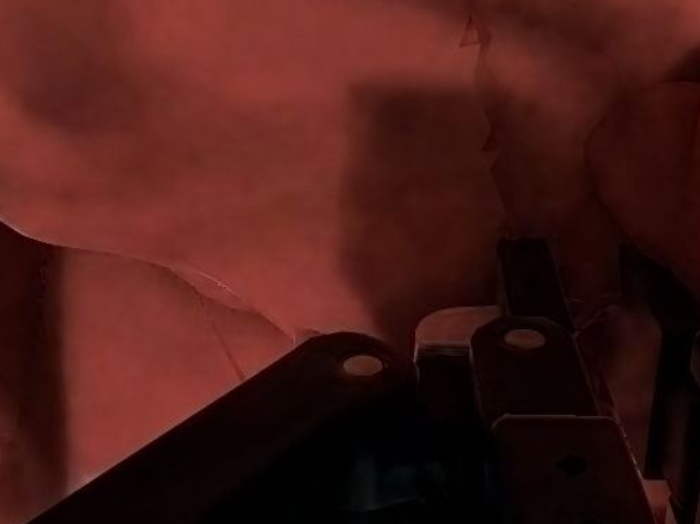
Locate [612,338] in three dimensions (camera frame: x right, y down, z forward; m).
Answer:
(0.037, 0.011, 0.160)

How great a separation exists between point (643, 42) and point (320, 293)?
0.06 meters

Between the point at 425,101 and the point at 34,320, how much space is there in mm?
98

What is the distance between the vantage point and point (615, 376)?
0.16m

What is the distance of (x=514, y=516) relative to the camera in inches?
3.61

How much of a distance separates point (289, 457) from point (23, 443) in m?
0.13

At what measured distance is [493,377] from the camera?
117mm

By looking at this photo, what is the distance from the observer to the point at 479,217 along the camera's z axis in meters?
0.16

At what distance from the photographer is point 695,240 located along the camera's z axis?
143 mm

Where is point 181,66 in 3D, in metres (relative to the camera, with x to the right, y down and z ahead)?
(-0.023, -0.027, 0.155)

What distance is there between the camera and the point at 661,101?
154mm

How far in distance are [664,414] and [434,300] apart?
1.39 inches

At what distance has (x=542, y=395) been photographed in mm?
114

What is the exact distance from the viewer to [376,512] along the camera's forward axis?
0.417 ft

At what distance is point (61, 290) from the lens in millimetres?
200

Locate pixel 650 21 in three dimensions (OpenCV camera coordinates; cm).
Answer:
(4.1, -3.3, 15.1)
